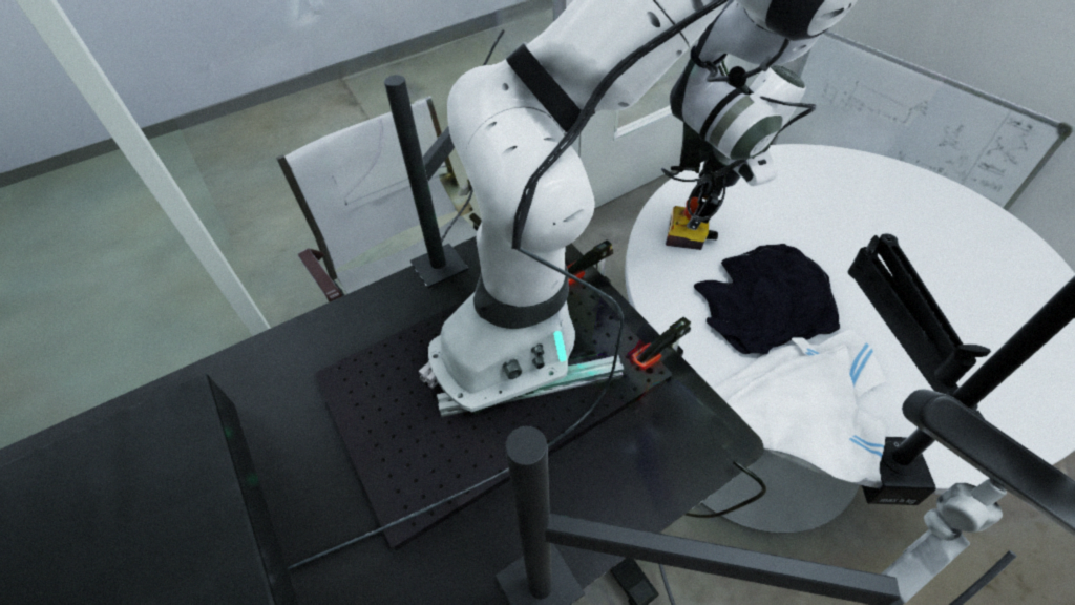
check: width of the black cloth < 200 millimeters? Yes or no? no
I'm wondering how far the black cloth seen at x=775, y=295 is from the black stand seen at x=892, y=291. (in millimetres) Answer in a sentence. A straight line from the black stand seen at x=892, y=291 to the black cloth seen at x=775, y=295 would be 262 millimeters long.
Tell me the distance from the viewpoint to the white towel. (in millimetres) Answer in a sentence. The white towel has a depth from the camera of 976 millimeters.
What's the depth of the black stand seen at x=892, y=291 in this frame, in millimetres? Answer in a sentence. By my estimate, the black stand seen at x=892, y=291 is 836 millimeters from the camera.
